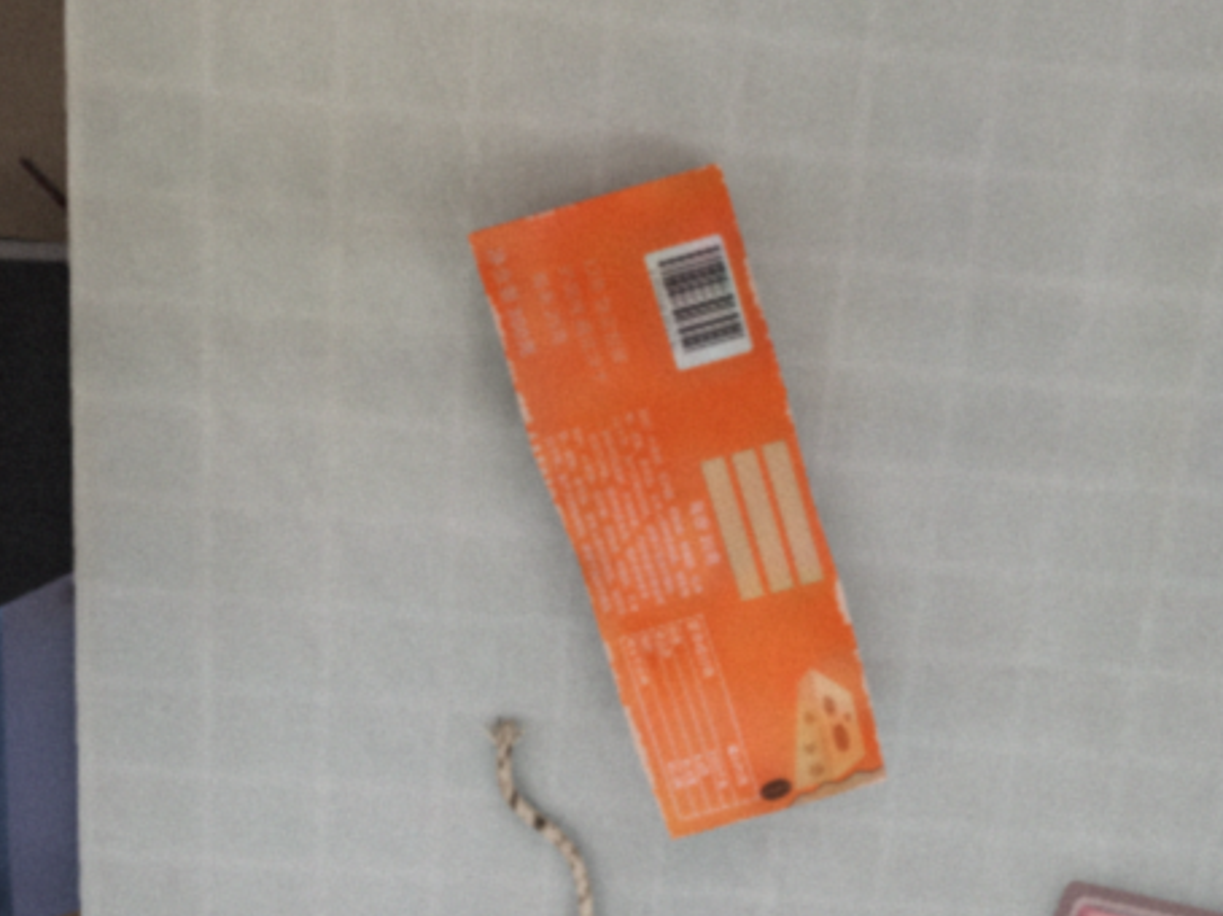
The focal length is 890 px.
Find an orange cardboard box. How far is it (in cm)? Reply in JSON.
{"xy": [709, 688], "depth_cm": 31.6}
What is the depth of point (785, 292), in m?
0.344
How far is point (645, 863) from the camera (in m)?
0.386
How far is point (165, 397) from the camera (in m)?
0.346
